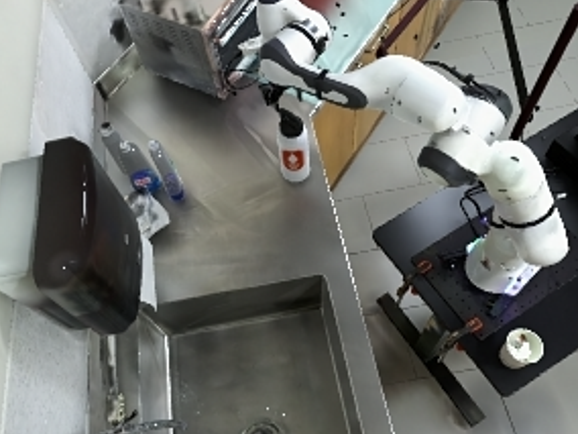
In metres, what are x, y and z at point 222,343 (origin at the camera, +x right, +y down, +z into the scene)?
(-0.223, 0.411, 1.681)

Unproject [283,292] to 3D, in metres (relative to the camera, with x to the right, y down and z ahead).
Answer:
(-0.022, 0.227, 1.575)

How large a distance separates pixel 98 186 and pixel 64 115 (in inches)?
21.58

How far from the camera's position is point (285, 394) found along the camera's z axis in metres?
1.60

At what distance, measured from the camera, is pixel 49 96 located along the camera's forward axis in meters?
1.40

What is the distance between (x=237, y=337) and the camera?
5.538ft

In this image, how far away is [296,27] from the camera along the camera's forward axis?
108.1cm

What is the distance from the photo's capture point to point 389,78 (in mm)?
998

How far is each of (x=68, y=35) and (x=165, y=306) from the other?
0.94m

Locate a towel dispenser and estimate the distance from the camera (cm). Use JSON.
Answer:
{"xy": [78, 223], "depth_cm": 97.9}

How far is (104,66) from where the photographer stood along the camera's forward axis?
6.007ft

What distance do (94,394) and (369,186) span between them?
1.72m

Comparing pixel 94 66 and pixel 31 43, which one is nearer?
pixel 31 43

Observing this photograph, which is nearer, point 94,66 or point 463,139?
point 463,139

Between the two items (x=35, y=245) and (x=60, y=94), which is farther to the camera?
(x=60, y=94)

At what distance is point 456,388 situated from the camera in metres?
2.07

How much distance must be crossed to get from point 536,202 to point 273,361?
919 mm

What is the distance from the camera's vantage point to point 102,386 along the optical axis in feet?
4.55
